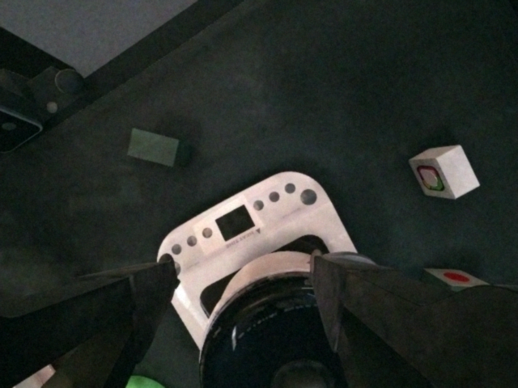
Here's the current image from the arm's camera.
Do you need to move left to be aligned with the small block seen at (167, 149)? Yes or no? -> yes
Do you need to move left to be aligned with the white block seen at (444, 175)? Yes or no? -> no
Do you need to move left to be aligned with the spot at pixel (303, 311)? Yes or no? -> no
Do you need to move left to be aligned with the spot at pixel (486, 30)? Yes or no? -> no
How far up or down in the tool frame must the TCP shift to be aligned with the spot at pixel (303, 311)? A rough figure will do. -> Down: 4 cm.
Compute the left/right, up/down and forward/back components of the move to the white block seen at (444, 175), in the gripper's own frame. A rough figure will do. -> Right: 15 cm, up: 3 cm, forward: 10 cm.
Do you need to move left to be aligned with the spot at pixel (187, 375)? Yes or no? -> yes
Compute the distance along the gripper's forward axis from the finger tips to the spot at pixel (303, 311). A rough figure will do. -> Roughly 3 cm.
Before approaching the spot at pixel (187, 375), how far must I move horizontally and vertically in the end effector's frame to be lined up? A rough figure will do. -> Left: 6 cm, down: 16 cm.
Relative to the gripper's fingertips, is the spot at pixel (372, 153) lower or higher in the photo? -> Higher.
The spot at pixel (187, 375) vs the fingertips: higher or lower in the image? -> Lower.
